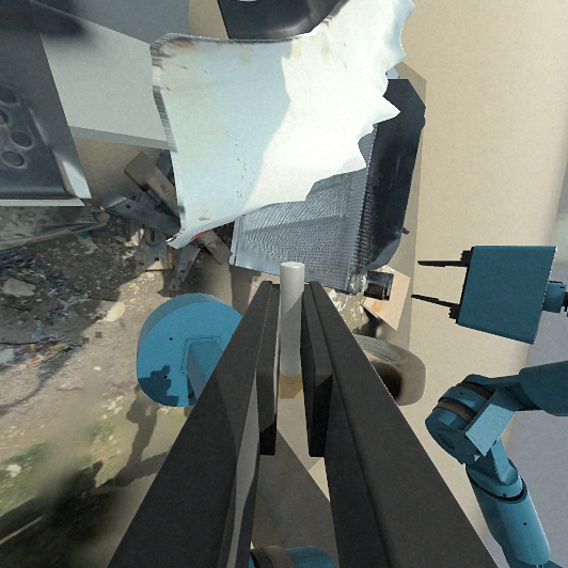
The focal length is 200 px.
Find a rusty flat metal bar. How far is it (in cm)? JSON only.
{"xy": [144, 180], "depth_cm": 94.0}
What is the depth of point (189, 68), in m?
0.097
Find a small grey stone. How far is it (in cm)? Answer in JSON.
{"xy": [27, 290], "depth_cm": 83.1}
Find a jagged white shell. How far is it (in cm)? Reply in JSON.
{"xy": [318, 107], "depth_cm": 14.3}
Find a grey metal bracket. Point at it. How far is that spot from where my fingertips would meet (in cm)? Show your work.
Where the fingertips would meet: pixel (290, 311), depth ≈ 7.5 cm
Grey metal bracket: pixel (187, 258), depth ≈ 111.8 cm
Forward = object depth - fingertip depth = 111.8 - 7.5 = 104.3 cm
Right of the fingertips ≈ -52.6 cm
Down from the fingertips ≈ -11.2 cm
Straight-line distance = √(forward² + right² + down²) = √(104.3² + (-52.6)² + (-11.2)²) = 117.3 cm
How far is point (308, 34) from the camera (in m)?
0.133
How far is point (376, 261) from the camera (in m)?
0.504
